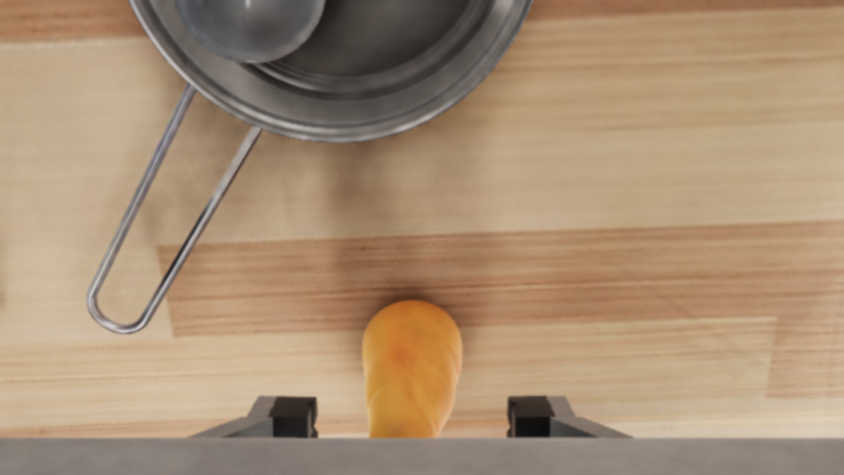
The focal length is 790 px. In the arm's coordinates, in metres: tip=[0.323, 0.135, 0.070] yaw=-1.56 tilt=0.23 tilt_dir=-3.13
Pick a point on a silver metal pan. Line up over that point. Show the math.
Silver metal pan: pixel (409, 78)
Where the gripper would land: (413, 342)
Gap right in the image ≈ -0.002 m
Gap up in the image ≈ 0.082 m
Image right, in the arm's axes = (cos(yaw), sin(yaw)) = (cos(-1.56), sin(-1.56)) = (0.011, -1.000)
Image up, in the arm's axes = (-sin(yaw), cos(yaw)) = (1.000, 0.011)
Move = gap right × image right + gap up × image up = -0.002 × (0.011, -1.000) + 0.082 × (1.000, 0.011) = (0.082, 0.003) m
Goal = tip + move = (0.323, 0.135) + (0.082, 0.003) = (0.405, 0.138) m
Length of the move = √(0.082² + 0.003²) = 0.082 m
Lined up before the move (within 0.02 m)? 0.082 ≥ 0.02, so no
